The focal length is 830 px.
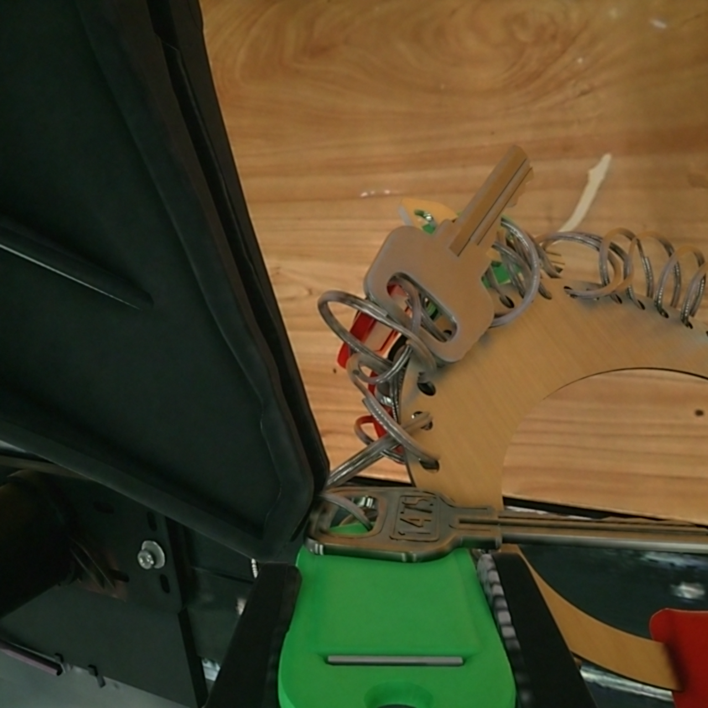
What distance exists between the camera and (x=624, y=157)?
25.9cm

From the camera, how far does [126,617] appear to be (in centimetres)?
45.9

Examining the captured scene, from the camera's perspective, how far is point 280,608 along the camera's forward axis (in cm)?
8.6

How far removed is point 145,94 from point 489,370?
0.08 m

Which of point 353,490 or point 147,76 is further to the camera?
point 353,490

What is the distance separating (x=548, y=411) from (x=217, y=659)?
243 mm

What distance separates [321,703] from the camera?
70mm

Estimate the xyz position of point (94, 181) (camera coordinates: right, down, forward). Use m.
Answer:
(-0.033, -0.022, 0.107)

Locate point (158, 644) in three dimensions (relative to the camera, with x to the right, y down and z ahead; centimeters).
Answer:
(-10.6, 15.7, 45.1)

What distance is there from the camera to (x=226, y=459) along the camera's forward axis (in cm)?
10.9

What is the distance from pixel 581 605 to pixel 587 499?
0.04 metres

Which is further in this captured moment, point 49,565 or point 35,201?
point 49,565

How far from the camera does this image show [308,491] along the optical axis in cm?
10.7

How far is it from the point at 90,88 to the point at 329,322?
0.06m

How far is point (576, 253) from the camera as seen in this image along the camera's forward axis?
27.7 cm

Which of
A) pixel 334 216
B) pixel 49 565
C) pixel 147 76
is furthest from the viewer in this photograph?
pixel 49 565

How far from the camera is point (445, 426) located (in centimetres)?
13.7
